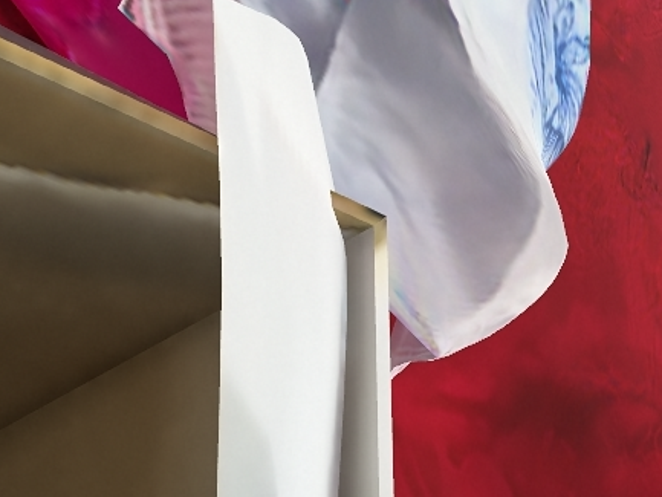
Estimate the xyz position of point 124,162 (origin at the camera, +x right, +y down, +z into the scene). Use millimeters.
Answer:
(-25, -11, 149)

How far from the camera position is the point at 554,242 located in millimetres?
320

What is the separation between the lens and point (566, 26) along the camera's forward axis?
0.408 m

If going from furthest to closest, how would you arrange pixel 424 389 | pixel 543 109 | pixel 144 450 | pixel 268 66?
pixel 424 389 > pixel 543 109 > pixel 144 450 > pixel 268 66

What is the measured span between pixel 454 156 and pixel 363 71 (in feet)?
0.113

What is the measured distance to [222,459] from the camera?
0.103m

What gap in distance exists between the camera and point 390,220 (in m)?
0.329

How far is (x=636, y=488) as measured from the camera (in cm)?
63.8

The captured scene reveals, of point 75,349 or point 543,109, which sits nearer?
point 75,349

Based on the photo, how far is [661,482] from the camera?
0.656 m

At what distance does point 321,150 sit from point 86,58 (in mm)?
291

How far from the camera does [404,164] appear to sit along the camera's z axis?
0.330 metres

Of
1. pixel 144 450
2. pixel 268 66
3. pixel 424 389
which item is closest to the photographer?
pixel 268 66

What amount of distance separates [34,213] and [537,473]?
1.505 ft

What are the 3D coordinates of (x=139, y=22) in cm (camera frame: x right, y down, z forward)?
(-5.3, -6.3, 34.1)

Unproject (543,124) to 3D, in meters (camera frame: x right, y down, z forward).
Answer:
(0.064, -0.037, 0.378)

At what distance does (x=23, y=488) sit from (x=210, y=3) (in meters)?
0.164

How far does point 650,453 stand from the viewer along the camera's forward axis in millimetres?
659

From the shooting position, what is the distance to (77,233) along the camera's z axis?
0.164 metres

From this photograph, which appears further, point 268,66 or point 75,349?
point 75,349

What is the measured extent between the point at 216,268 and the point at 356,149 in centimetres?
16.1

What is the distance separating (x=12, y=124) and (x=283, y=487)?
0.053 m
